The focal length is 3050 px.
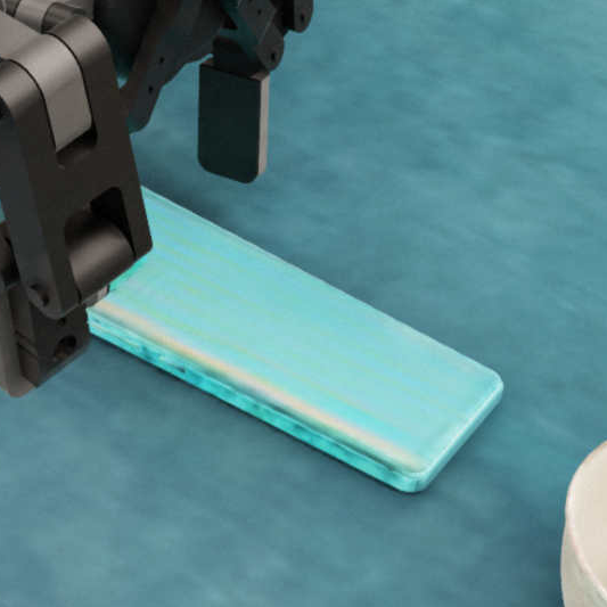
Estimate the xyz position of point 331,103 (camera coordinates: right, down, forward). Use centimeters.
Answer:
(1.0, -7.0, 107.1)

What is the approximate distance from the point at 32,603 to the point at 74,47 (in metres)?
0.303

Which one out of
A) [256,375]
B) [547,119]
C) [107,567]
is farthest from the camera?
[547,119]

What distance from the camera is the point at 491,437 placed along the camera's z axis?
0.933 meters

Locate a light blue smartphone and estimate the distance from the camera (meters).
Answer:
[375,423], 0.914 meters

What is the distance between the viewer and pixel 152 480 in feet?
2.908

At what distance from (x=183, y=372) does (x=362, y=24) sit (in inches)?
9.34

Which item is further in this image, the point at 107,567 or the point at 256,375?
the point at 256,375

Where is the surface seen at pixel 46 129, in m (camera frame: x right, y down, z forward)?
(-0.047, -0.032, 0.563)

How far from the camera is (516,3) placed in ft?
3.779

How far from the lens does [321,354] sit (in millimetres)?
936

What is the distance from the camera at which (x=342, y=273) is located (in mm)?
988

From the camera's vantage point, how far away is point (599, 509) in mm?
860

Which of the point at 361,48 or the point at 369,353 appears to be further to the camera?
the point at 361,48

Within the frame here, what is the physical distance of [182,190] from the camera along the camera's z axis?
1.009 metres

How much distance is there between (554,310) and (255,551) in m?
0.171

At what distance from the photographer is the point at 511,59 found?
111.8 cm

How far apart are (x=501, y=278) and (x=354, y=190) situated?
62 millimetres
